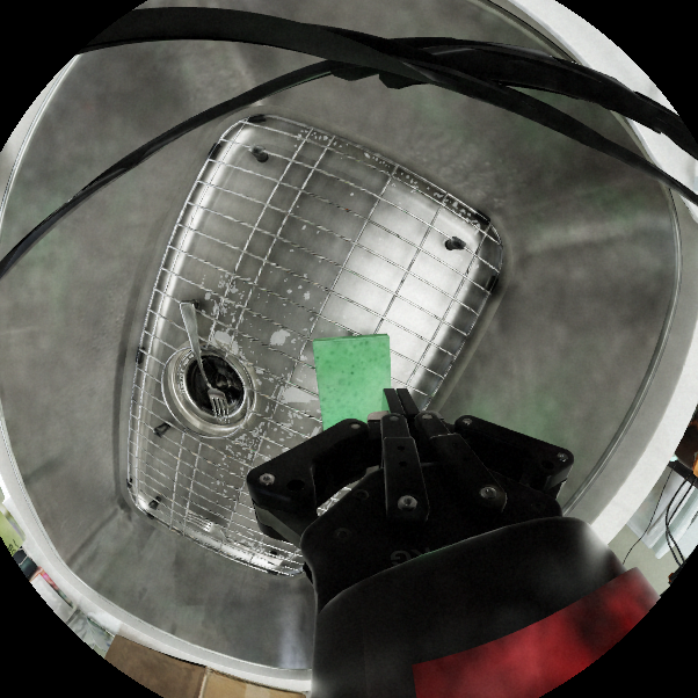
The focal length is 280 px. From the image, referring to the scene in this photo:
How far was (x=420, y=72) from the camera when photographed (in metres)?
0.022

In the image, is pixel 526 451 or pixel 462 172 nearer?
pixel 526 451

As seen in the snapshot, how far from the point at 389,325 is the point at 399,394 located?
0.539 feet

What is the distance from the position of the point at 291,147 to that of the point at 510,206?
0.244 metres

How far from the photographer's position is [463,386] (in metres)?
0.277

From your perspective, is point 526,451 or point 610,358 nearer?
point 526,451

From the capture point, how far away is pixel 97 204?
136 millimetres

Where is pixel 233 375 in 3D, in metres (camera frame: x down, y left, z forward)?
(0.036, 0.159, 0.356)

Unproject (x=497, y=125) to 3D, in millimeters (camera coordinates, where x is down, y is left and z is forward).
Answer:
(-158, -106, 129)

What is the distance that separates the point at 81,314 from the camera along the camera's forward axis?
0.172 metres

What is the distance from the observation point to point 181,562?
321 mm

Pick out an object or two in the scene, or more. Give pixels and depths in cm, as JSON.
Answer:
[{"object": "wire grid", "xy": [261, 152], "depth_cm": 22.7}]

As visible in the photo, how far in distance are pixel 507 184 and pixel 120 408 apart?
526mm

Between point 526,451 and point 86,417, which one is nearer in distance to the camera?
point 526,451

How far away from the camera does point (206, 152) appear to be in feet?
0.736

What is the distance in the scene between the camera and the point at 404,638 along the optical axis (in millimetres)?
23

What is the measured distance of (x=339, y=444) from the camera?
10.3cm

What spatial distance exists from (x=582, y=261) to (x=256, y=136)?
14.10 inches
